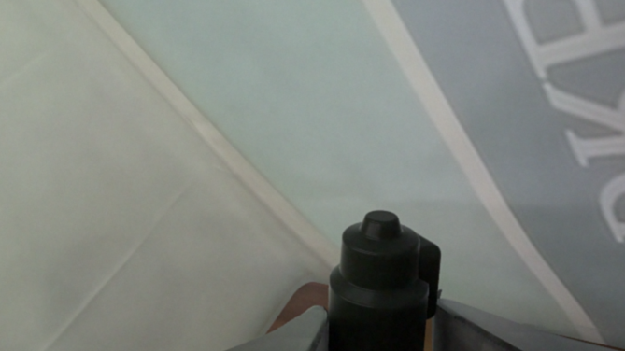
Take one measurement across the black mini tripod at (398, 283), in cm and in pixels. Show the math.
True span ≈ 2.1 cm
Edges: (328, 282), (437, 285)
Span in the image = √((437 - 328)² + (285 - 282)²) = 109 px
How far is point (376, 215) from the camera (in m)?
0.083
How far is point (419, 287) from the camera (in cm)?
8.1
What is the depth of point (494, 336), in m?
0.063
